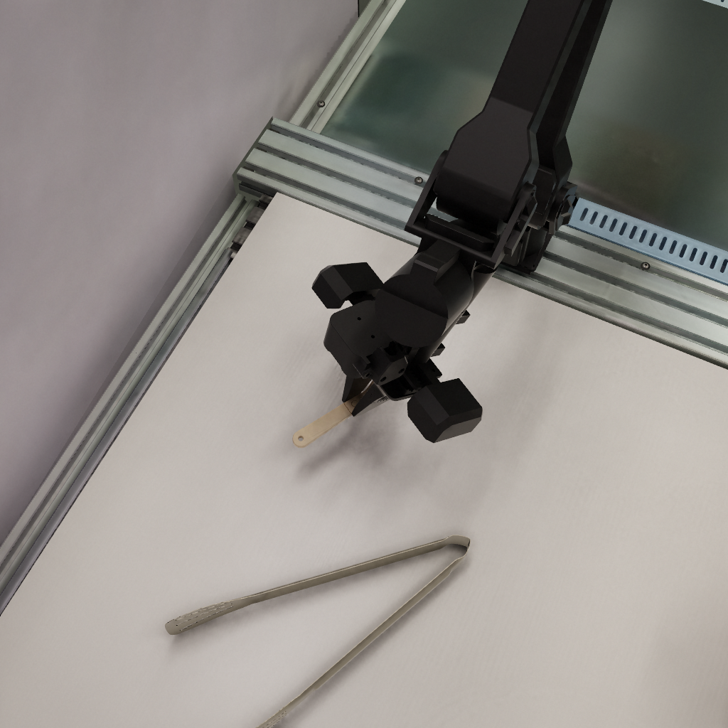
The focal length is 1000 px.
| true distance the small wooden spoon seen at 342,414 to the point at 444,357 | 13.6 cm. |
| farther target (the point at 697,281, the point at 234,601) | The point at 697,281. |
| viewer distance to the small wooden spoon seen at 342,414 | 91.3 cm. |
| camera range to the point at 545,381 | 97.7 cm. |
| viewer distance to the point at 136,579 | 88.9 cm. |
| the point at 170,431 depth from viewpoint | 95.6 cm. |
